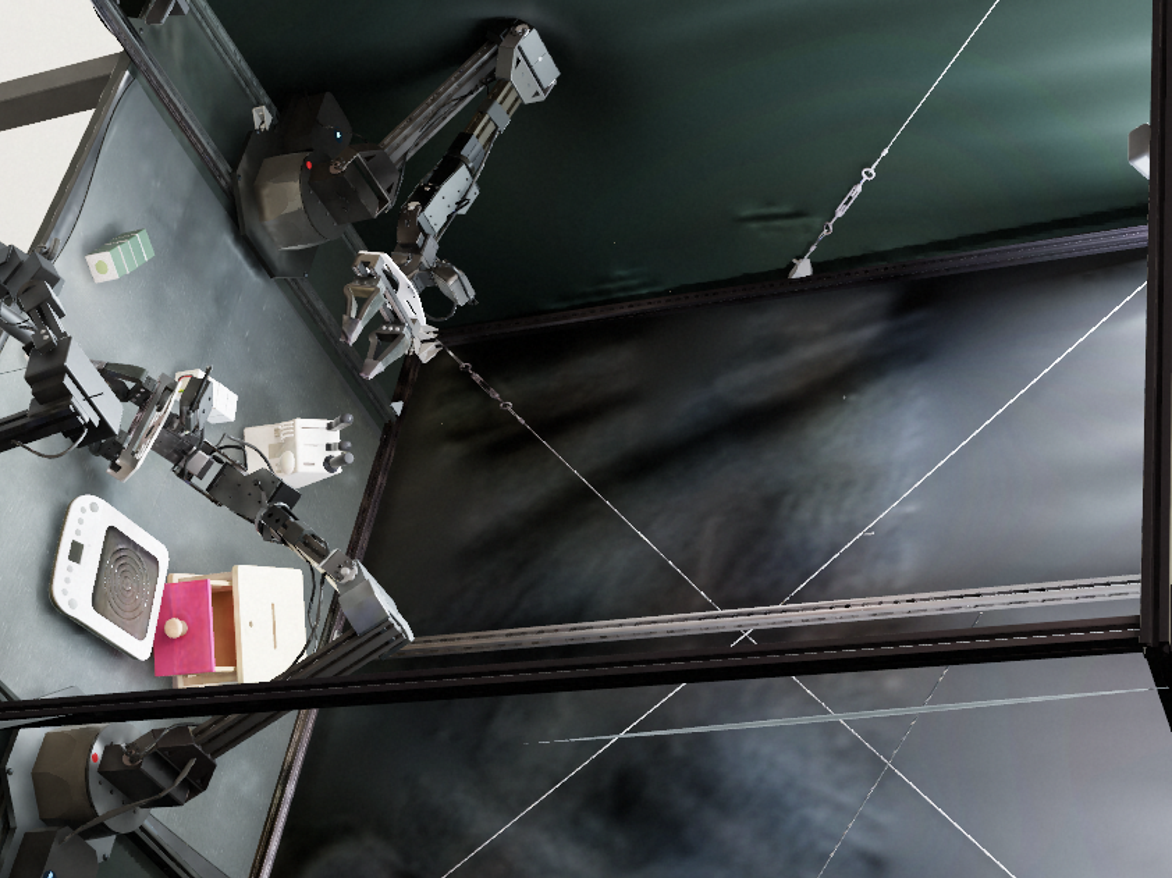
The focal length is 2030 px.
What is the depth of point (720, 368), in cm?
290.3
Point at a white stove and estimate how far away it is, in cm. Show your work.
Position in the image: (106, 586)
Opposite edges: (96, 635), (120, 513)
Apparent size = √((120 − 96)² + (635 − 513)²) = 124 px
Physical size ≈ 15.5 cm
Depth = focal length × physical size ÷ apparent size = 2030 × 15.5 ÷ 124 = 253.8 cm
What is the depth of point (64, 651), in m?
2.37
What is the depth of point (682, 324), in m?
2.99
